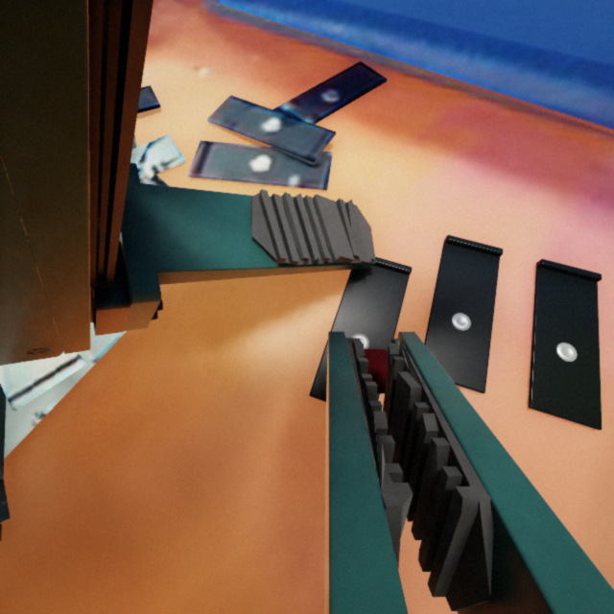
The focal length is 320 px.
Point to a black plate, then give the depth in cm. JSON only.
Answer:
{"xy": [455, 311], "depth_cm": 11.6}

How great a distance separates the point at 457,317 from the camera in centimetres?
11.5

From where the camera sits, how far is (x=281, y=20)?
0.189 meters

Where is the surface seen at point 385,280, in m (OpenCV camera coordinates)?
(0.030, -0.010, 0.122)

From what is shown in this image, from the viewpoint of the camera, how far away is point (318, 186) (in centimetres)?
14.0

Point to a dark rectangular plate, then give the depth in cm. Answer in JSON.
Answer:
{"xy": [324, 98], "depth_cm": 16.4}

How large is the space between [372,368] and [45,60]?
9.2cm

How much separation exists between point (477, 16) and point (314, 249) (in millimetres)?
163

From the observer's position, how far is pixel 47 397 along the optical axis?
4.14 inches

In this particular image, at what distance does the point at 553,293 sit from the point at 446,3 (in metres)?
0.163

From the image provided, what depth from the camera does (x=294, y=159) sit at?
0.481 ft

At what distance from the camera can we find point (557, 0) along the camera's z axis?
0.563 feet

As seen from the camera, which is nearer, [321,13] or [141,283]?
[141,283]

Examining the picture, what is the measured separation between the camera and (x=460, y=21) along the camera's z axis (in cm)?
15.6

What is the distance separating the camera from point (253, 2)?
190mm

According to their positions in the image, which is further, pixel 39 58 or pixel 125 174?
pixel 125 174

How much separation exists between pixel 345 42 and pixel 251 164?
4.06 inches

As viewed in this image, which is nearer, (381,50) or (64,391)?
(64,391)

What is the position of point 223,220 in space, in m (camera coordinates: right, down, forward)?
(-0.023, -0.024, 0.089)
